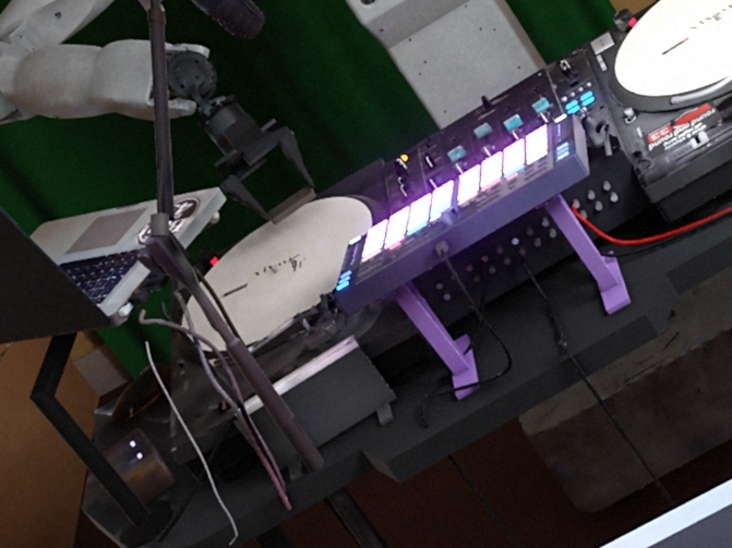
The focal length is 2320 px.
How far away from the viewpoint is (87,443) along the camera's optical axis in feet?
9.583

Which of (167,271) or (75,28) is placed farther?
(75,28)

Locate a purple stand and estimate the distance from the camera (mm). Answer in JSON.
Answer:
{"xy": [426, 315], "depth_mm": 2766}

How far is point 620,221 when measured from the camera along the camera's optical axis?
2860 mm

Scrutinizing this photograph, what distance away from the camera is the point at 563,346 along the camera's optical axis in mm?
2715

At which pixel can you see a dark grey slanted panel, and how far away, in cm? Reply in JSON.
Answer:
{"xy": [351, 387], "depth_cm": 286.3}

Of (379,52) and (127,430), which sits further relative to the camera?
(379,52)

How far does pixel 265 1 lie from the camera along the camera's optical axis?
492.6cm

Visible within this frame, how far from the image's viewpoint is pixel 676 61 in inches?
115.58

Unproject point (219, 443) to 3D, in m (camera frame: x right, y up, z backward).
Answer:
(-0.181, -0.211, -2.880)

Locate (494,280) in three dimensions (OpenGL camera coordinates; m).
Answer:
(0.160, -0.008, -2.886)

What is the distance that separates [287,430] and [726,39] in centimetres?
73.9

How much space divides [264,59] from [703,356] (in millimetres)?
1601

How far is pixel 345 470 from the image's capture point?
9.357 feet

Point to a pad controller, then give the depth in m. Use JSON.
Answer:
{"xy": [412, 248], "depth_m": 2.676}

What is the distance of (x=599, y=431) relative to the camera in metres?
3.809

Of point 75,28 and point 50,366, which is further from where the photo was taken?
point 75,28

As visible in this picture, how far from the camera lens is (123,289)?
110.43 inches

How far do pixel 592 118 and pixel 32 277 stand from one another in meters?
0.737

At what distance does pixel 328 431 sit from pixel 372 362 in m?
0.104
